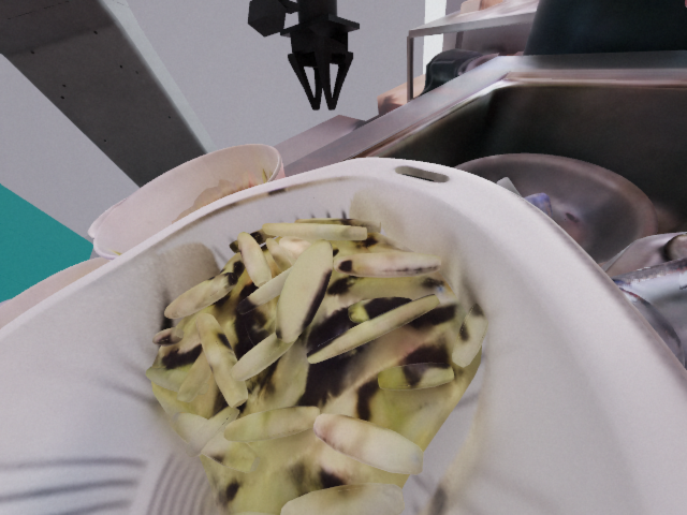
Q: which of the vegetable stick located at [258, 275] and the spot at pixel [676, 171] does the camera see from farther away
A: the spot at pixel [676, 171]
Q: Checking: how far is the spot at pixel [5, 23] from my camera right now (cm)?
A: ~32.4 centimetres
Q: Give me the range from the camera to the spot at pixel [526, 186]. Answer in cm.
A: ~48.4 centimetres
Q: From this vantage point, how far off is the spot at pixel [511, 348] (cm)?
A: ~7.6 centimetres
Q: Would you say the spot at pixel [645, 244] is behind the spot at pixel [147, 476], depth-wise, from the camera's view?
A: yes
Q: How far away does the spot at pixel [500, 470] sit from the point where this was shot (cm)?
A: ~7.4 centimetres
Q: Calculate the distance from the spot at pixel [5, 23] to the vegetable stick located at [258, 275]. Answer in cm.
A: ~60.9 centimetres
